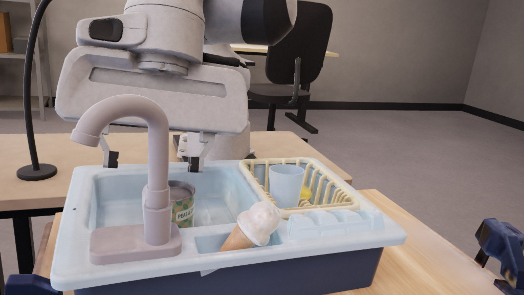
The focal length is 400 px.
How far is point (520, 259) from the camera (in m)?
0.508
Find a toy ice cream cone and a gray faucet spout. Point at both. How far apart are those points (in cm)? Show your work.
Toy ice cream cone: pixel (240, 238), depth ≈ 42.4 cm
Gray faucet spout: pixel (159, 177), depth ≈ 37.1 cm
Gap across the image ≈ 10.0 cm
Depth gap = 42.4 − 37.1 = 5.3 cm
Total distance = √(gap across the image² + depth gap²) = √(10.0² + 5.3²) = 11.3 cm
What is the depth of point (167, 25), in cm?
40.2
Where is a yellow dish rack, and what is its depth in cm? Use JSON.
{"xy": [243, 166], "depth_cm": 61.7}
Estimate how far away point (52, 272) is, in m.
0.357
